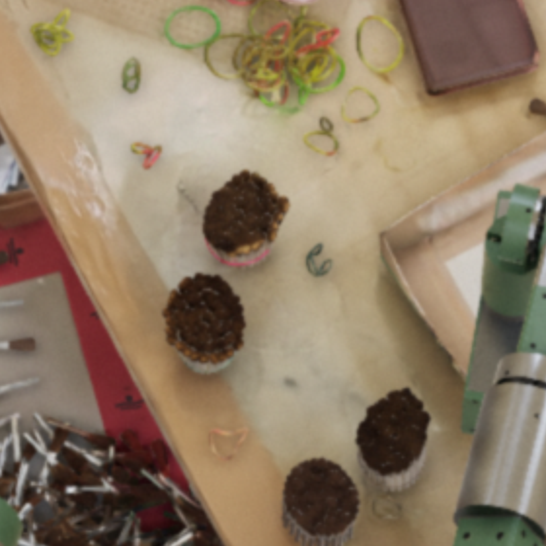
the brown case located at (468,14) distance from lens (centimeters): 340
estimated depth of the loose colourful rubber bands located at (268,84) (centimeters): 339
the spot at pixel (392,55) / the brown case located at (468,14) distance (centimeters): 7
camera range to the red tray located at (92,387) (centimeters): 355
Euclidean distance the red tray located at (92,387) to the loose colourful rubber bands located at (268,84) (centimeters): 31
